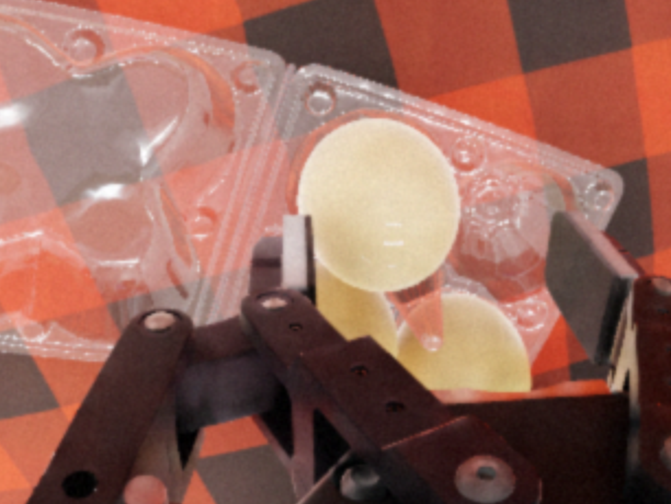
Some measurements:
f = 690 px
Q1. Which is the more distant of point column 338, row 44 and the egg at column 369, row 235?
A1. point column 338, row 44

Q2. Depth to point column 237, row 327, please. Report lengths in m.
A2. 0.122 m

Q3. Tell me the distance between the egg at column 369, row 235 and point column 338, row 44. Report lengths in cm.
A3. 7.4 cm

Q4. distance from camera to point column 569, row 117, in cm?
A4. 21.9 cm

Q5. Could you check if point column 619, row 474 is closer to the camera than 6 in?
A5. yes

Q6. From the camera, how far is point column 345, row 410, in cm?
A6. 8.8 cm

